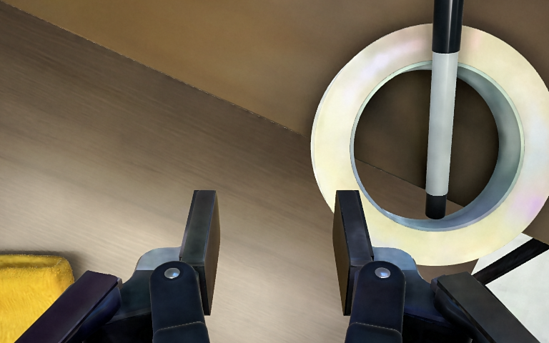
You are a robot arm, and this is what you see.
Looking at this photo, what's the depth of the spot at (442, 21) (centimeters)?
About 22.1 centimeters

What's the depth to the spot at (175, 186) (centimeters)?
About 40.3 centimeters

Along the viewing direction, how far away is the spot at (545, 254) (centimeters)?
About 112.6 centimeters

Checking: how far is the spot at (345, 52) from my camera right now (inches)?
About 10.4 inches

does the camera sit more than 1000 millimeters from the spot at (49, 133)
Nope

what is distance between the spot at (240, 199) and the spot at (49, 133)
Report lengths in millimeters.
About 153 millimeters

